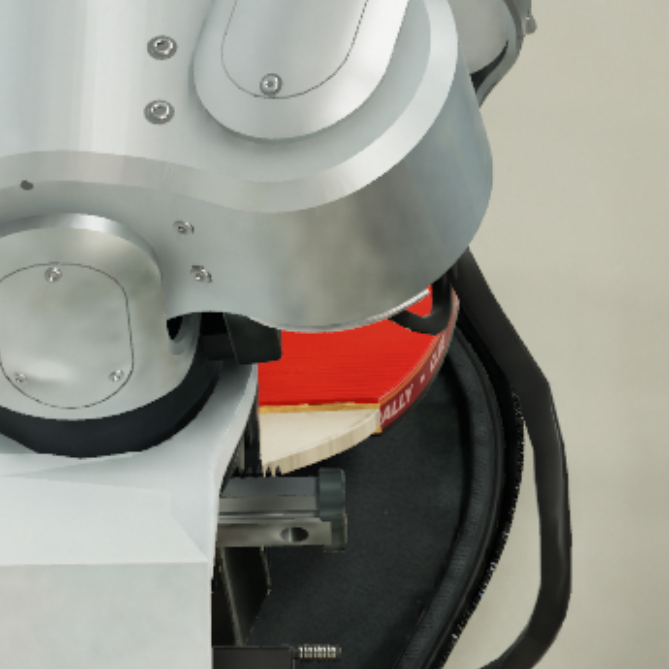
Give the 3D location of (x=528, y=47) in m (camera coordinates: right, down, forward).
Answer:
(0.054, -0.080, 1.048)

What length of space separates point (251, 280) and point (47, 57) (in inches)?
2.11

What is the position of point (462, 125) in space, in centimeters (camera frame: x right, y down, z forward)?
(2.3, -3.7, 66.6)

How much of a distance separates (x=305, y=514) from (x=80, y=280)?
0.110 meters

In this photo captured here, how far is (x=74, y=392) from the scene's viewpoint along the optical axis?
2.290 feet

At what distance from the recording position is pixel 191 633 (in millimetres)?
714

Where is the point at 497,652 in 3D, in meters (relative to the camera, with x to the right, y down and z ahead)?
(0.038, 0.075, 0.894)

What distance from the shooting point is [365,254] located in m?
0.665

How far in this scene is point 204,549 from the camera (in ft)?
2.362

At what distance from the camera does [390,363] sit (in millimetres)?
882

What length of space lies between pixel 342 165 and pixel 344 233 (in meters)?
0.015

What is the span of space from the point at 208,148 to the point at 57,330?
0.156ft

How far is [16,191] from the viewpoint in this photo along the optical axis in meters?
0.660

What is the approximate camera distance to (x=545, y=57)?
3.428 ft

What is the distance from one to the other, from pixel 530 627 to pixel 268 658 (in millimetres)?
63

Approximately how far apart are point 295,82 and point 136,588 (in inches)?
4.51

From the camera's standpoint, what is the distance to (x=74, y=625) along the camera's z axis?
715mm

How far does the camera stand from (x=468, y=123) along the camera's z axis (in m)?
0.670
